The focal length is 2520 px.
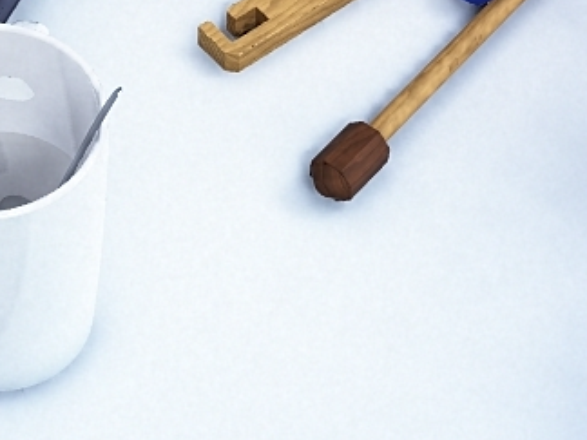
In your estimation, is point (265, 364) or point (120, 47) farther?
point (120, 47)

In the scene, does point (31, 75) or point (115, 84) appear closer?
point (31, 75)

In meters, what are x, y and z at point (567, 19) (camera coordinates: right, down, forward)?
(0.114, -0.084, 1.051)

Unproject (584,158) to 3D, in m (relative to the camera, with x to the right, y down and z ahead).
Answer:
(0.116, -0.025, 1.010)

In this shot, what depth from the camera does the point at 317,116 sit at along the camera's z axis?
101.6cm

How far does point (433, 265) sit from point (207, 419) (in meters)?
0.111

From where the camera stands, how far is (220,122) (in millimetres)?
1012

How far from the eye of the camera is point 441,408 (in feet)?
3.089

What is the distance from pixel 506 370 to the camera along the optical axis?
3.124 ft

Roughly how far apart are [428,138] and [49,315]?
19.4cm

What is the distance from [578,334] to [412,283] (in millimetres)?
66

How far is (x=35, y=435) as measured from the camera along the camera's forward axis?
3.043 ft

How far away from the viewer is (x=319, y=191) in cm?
98.4

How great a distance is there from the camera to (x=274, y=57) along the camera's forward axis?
1.033 meters

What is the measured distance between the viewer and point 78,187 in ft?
2.764

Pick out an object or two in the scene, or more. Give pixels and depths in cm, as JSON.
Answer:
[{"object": "wooden rod", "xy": [357, 162], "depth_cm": 98.0}, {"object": "side bar", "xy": [287, 19], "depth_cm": 102.8}]

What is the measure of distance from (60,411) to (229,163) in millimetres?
130

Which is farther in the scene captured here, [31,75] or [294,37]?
[294,37]
